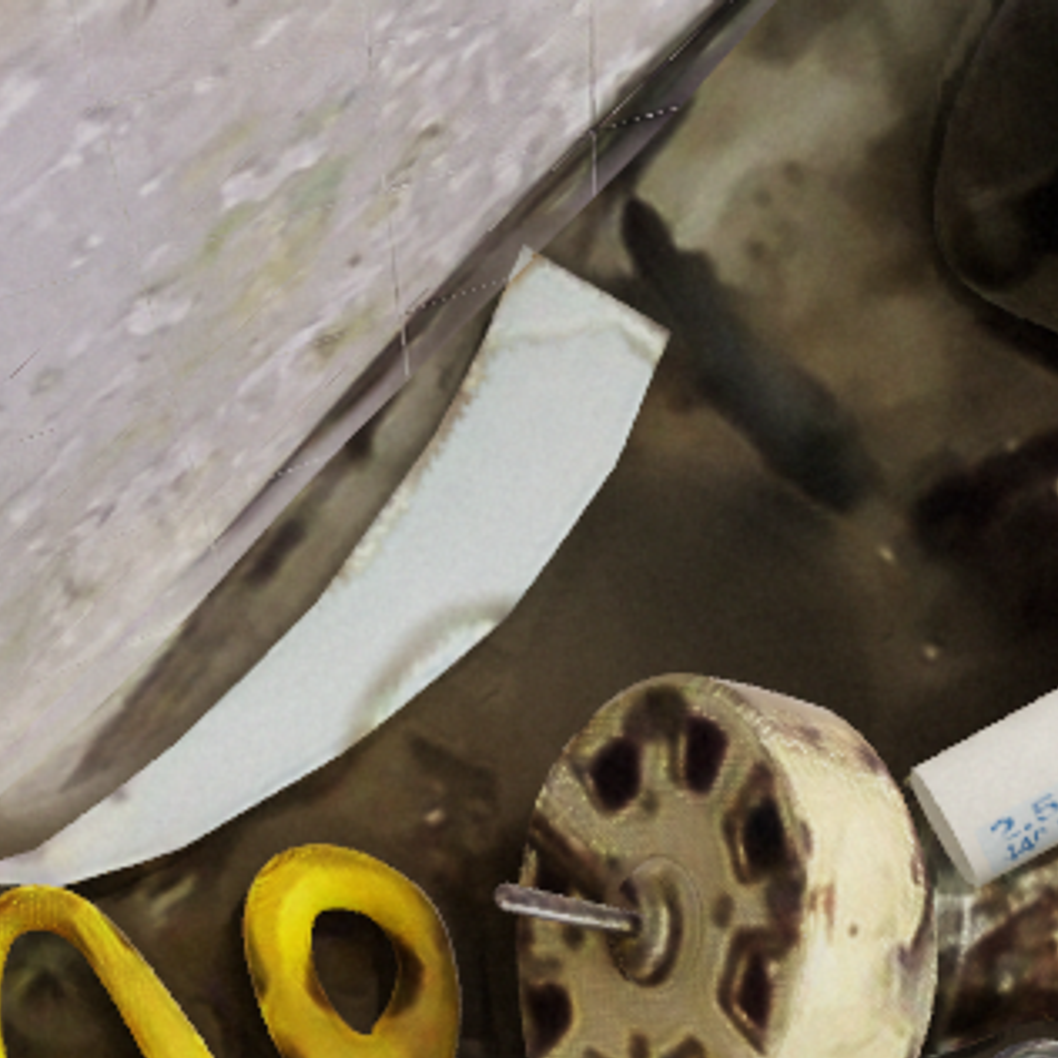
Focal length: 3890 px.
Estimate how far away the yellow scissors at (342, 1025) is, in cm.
78.6
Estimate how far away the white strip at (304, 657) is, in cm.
84.3
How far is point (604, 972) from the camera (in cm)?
75.2
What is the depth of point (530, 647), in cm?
82.3
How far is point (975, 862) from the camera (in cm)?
77.5
